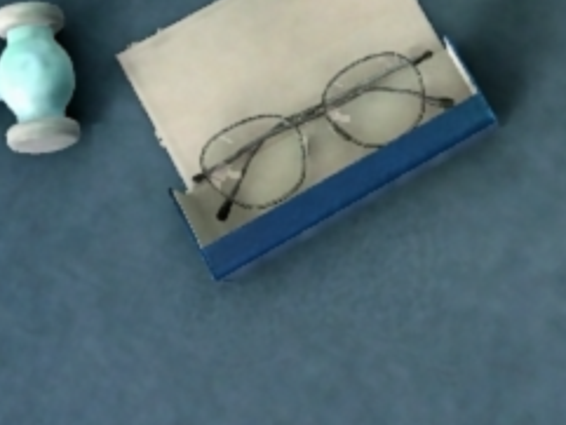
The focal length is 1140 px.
depth of the eyeglasses at [358, 104]
Tell me briefly. -> I'd say 23.5 inches.
Report the depth value at the glasses case at [318, 12]. Tell me briefly. -> Depth: 24.7 inches.
For this image, determine the depth of the spot at pixel [130, 15]. Tell me briefly. -> Roughly 25.5 inches from the viewpoint.
From where this photo was taken, how far away is the spot at pixel [308, 146]? Tell me briefly. -> 24.1 inches.
